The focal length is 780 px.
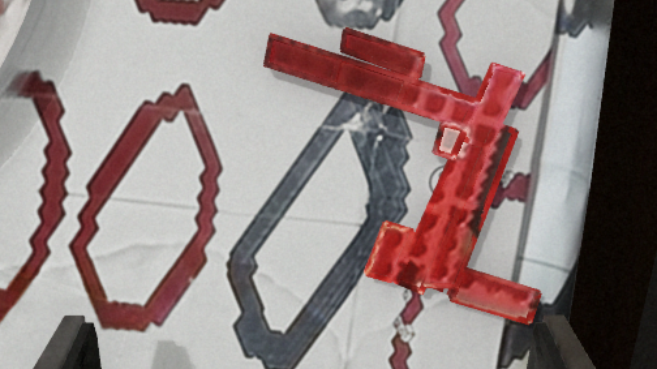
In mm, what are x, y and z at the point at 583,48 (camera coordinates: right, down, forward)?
(61, -32, 186)

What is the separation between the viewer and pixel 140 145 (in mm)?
184

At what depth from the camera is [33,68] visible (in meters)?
0.18

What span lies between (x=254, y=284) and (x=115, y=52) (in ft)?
0.21

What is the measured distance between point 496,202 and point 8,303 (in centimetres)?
12.0

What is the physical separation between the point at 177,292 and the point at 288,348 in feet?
0.10

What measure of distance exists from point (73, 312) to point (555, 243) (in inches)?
4.62

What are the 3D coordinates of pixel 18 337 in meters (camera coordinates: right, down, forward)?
(-0.075, 0.037, 0.185)

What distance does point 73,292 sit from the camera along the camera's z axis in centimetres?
18.5

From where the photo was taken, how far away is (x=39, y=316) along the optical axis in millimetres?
185

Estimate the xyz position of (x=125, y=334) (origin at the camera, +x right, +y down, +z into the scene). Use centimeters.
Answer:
(-4.9, 3.6, 18.6)

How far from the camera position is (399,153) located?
0.609 ft

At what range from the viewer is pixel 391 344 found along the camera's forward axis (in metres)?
0.19

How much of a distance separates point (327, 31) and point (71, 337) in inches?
3.54

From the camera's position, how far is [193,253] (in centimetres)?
18.6

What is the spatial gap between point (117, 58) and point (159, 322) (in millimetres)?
64

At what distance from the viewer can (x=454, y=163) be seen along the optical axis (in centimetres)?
18.1

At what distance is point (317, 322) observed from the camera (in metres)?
0.19
